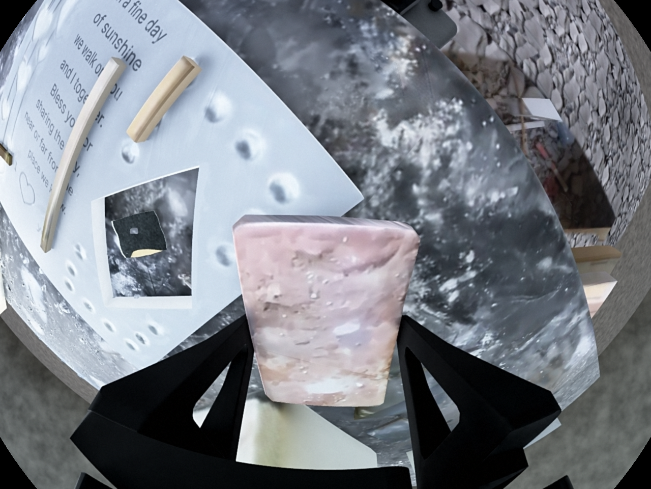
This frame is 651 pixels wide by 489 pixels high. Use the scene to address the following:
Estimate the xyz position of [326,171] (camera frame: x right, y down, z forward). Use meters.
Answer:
(0.001, -0.032, 0.111)

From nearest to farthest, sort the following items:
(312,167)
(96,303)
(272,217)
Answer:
(272,217) < (312,167) < (96,303)

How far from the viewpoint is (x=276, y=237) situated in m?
0.09

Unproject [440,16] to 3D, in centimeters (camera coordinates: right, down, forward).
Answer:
(35.8, -70.7, 53.2)

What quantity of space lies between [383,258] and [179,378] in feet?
0.24

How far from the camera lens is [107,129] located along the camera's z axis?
0.10 metres

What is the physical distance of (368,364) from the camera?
0.374 ft

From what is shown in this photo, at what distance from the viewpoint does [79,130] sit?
8.6cm

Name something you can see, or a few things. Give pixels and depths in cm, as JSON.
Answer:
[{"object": "thin wooden stick", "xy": [61, 178], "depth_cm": 9.6}, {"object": "small black sandpaper scrap", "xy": [153, 242], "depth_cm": 13.5}, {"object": "short wooden stick", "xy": [185, 63], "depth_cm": 7.9}, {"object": "pink marbled slab", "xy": [345, 309], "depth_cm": 9.9}]

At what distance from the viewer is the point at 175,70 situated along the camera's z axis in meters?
0.08

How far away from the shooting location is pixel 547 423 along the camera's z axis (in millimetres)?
36

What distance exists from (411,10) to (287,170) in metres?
0.84

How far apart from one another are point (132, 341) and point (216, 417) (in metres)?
0.14

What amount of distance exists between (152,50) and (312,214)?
0.12m

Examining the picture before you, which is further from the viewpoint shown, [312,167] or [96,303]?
[96,303]

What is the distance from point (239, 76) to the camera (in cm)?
9.2

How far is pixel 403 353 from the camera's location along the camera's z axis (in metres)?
0.10

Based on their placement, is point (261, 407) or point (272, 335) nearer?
point (272, 335)
